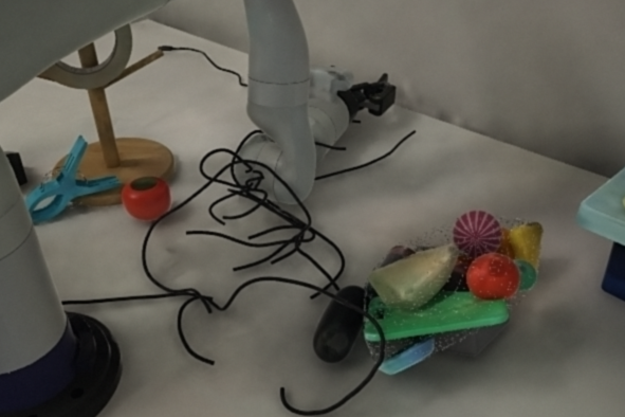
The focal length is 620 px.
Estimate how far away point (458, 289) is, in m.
0.573
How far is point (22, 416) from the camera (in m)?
0.502
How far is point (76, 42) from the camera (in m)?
0.420
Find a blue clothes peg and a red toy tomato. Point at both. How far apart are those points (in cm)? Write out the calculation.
Blue clothes peg: at (63, 184), depth ≈ 75.4 cm
Red toy tomato: at (135, 199), depth ≈ 72.5 cm
Difference in the image plane ≈ 9.7 cm
Depth difference = 75.4 − 72.5 = 2.9 cm
Total distance = √(difference in the image plane² + depth difference²) = √(9.7² + 2.9²) = 10.1 cm
